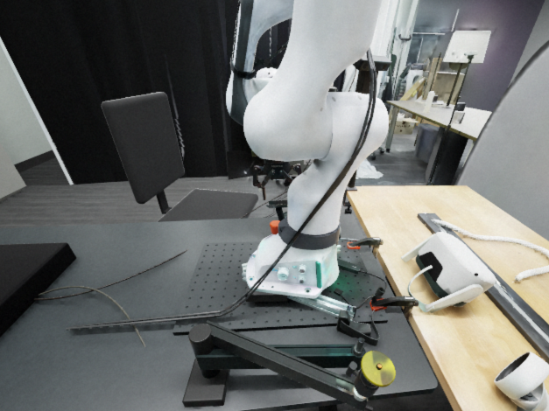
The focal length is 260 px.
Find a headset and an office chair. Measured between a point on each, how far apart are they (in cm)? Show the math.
Headset: at (439, 266), depth ≈ 61.1 cm
Office chair: at (144, 142), depth ≈ 125.8 cm
Gap in the image plane ≈ 121.2 cm
Depth gap = 125.8 - 61.1 = 64.7 cm
Distance = √(gap in the image plane² + depth gap²) = √(121.2² + 64.7²) = 137.4 cm
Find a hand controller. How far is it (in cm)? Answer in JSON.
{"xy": [526, 388], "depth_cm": 40.0}
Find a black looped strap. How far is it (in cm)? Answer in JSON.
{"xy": [355, 331], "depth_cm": 51.3}
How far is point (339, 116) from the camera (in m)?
0.395
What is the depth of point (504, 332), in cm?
56.5
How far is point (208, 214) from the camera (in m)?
1.421
